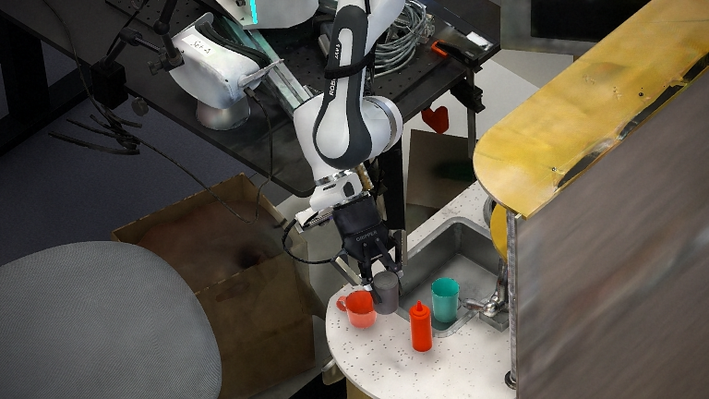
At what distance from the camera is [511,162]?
4274 millimetres

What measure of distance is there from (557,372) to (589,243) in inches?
10.18

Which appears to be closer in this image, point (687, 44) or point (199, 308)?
point (687, 44)

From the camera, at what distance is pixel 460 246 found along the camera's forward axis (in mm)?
4810

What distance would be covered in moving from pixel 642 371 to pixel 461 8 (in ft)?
2.44

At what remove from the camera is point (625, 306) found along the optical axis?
4628 millimetres

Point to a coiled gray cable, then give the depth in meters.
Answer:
(409,13), 4.890 meters

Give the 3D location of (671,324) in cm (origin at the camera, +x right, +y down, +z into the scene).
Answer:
(55.8, 22.0, 480.9)

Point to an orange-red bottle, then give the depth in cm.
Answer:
(422,329), 451.7 cm

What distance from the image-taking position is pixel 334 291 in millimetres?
5451

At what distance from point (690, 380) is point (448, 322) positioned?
1.810 ft

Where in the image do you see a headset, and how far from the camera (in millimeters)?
(226, 71), 4659 millimeters

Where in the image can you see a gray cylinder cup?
[386,283]

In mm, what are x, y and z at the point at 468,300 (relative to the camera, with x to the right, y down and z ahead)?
(192, 170, 4594)

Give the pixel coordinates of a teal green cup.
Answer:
(449,305)

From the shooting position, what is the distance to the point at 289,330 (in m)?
5.20

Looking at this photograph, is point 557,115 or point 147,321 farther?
point 147,321

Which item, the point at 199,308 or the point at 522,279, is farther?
the point at 199,308

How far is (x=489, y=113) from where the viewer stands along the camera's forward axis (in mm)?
5821

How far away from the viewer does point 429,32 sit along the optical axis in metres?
4.90

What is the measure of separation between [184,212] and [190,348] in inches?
20.68

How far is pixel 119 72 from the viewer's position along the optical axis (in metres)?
4.85
